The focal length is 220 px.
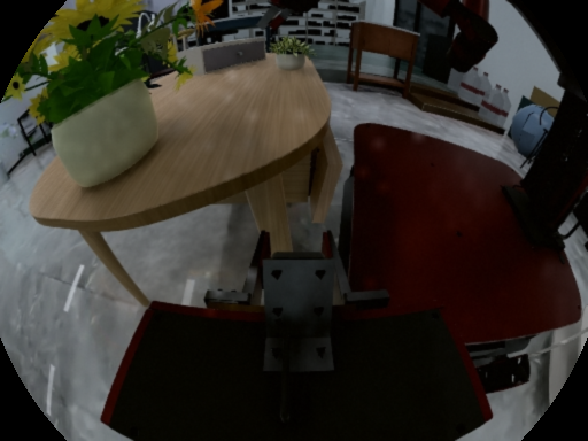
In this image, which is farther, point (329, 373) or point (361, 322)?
point (361, 322)

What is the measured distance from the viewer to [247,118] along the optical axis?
0.209m

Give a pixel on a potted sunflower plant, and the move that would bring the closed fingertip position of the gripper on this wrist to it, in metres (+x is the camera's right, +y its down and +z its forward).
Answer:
[121, 122], offset (-0.141, -0.098, -0.056)

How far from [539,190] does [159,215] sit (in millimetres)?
680

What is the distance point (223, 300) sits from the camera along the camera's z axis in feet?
0.343

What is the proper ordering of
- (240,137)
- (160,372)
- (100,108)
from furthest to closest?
(240,137), (100,108), (160,372)

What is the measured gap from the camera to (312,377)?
0.223ft

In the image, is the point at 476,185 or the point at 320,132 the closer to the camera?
the point at 320,132

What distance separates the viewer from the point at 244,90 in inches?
11.63

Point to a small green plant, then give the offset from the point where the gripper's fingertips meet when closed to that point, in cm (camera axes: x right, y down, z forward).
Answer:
(292,57), offset (-0.5, -36.7, 19.7)

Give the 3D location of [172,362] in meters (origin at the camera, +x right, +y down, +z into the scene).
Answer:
(-0.051, 0.060, 0.068)

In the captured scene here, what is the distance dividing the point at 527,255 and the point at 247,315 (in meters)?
0.483

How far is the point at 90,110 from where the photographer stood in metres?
0.098

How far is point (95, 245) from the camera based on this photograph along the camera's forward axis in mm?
309

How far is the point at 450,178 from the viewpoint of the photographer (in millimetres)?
371

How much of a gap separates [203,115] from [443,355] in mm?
301

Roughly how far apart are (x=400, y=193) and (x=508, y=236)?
9.67 inches

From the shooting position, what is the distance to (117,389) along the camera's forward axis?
4.9 cm

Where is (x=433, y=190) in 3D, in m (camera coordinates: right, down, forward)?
(0.257, -0.056, 0.342)
